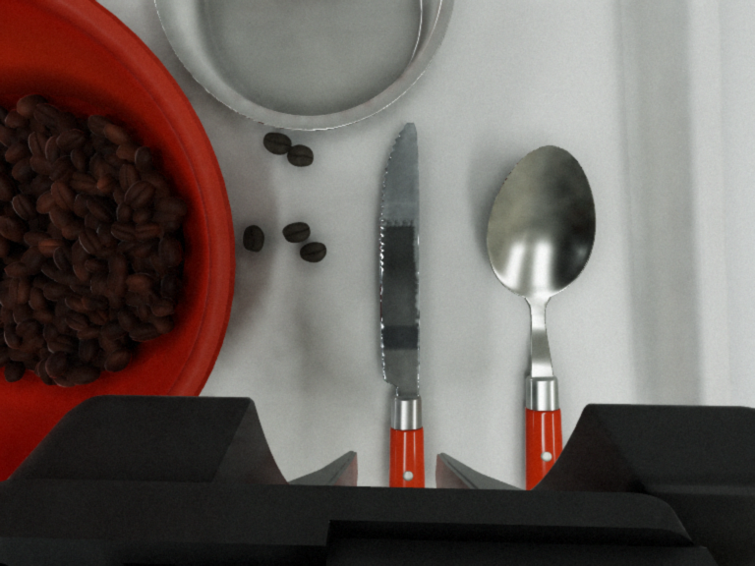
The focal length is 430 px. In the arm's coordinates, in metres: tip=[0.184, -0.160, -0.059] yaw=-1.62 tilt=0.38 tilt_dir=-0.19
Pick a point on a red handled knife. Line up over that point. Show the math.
Red handled knife: at (403, 427)
Spot straight below the gripper: (390, 414)
Gap right in the picture: about 0.005 m
Gap up in the picture: about -0.003 m
Picture right, in the arm's axes = (cos(yaw), sin(yaw)) = (cos(-1.62), sin(-1.62)) = (-0.049, -0.999)
Picture up, in the arm's axes = (-sin(yaw), cos(yaw)) = (0.999, -0.049)
Move = gap right * picture right + gap up * picture up = 0.005 * (-0.049, -0.999) + (-0.003) * (0.999, -0.049) = (-0.003, -0.005) m
New position = tip + move = (0.184, -0.160) + (-0.003, -0.005) = (0.181, -0.165) m
Length of the move = sqrt((-0.003)^2 + (-0.005)^2) = 0.006 m
Lined up to begin with (within 0.02 m)? 0.006 < 0.02, so yes
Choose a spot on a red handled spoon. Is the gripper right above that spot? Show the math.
Red handled spoon: at (532, 222)
Spot straight below the gripper: (390, 414)
Gap right in the picture: about 0.056 m
Gap up in the picture: about 0.084 m
Picture right, in the arm's axes = (cos(yaw), sin(yaw)) = (cos(-1.62), sin(-1.62)) = (-0.049, -0.999)
Picture up, in the arm's axes = (-sin(yaw), cos(yaw)) = (0.999, -0.049)
Move = gap right * picture right + gap up * picture up = 0.056 * (-0.049, -0.999) + 0.084 * (0.999, -0.049) = (0.081, -0.060) m
New position = tip + move = (0.184, -0.160) + (0.081, -0.060) = (0.265, -0.220) m
Length of the move = sqrt(0.081^2 + (-0.060)^2) = 0.101 m
Lined up (within 0.02 m)? 0.101 >= 0.02, so no
